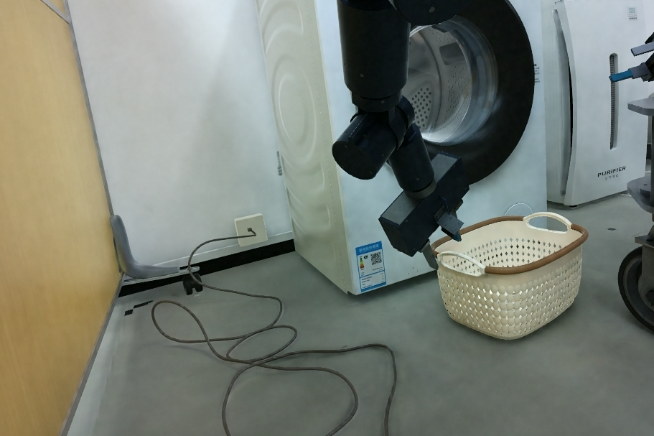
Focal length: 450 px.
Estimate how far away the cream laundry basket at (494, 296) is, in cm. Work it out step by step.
Actual size ≈ 28.1 cm
Edge pixels: (440, 292), (582, 261)
Size in pixels = sqrt((582 - 440)^2 + (292 - 261)^2) = 145 px
Depth = focal length * actual size / size in pixels = 450 * 28.1 / 145 = 87.2 cm
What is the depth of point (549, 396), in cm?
67.7
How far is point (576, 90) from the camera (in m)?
1.432
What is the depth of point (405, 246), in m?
0.695
